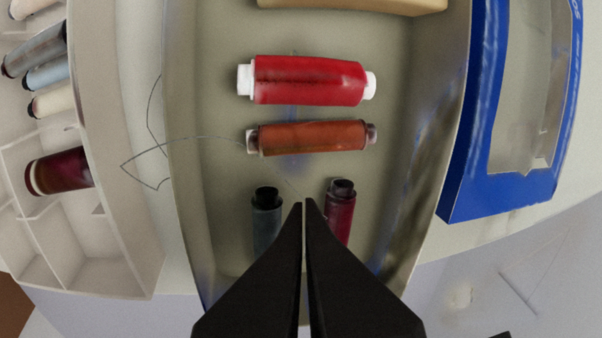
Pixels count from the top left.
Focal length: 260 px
If the end effector travels 3.5 cm straight along where it's pointed, does it stop short of the large red thread spool at x=305, y=79? Return a boolean.
False

I need the approach-axis distance from the fingertips to the brown thread spool at x=304, y=138. (Unit: centimeters)
1.6 cm.

